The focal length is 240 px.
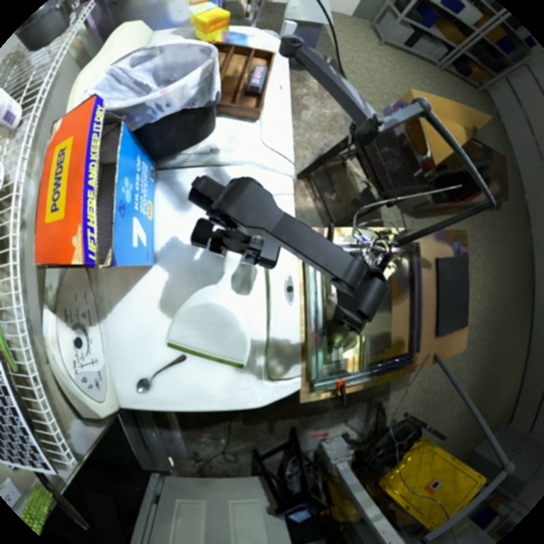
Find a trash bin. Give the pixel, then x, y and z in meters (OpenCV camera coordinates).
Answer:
(166, 76), at (-0.245, -0.454, 0.398)

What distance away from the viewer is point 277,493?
1.033 metres

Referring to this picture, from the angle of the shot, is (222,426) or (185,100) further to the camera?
(222,426)

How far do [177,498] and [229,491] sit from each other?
373 mm

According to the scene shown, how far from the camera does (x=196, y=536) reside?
741 mm

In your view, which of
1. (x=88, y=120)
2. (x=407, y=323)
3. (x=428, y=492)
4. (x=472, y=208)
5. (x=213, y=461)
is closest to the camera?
(x=88, y=120)

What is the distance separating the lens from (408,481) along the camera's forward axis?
106.8 cm

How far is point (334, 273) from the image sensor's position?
0.312 m

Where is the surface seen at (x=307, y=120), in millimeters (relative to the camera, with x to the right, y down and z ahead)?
(278, -1176, 1623)

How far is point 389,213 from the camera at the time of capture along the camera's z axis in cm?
173.0

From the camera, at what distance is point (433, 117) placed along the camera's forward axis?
1.181 feet

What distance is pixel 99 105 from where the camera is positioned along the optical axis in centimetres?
26.1

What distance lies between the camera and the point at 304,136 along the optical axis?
1617mm

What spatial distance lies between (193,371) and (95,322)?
29.5 centimetres

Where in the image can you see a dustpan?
(198, 334)

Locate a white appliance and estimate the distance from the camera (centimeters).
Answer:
(288, 268), 69.0 centimeters

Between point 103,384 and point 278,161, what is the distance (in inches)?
31.82

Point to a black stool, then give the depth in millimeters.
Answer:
[309,499], 892 millimeters

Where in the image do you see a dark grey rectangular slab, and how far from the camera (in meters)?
(447, 310), 0.853 meters

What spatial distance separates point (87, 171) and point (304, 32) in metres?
2.009

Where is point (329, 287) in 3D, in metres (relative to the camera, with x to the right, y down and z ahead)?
(0.178, 0.050, 0.742)
